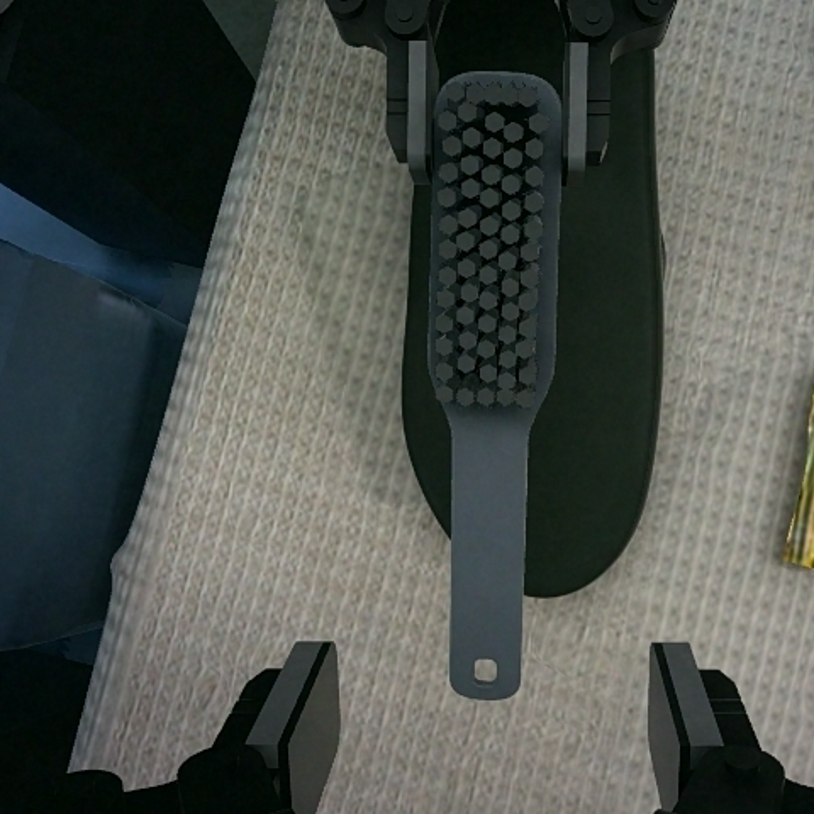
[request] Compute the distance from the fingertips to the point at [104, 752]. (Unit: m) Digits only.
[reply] 0.35
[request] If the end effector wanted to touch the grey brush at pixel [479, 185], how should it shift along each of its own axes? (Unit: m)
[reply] 0.01 to the left, 0.09 up, 0.12 forward
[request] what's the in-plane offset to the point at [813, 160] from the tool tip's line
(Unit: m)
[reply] 0.14 to the right, 0.09 up
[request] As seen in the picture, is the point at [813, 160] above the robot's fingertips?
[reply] yes
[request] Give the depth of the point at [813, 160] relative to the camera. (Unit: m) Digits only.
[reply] 0.50
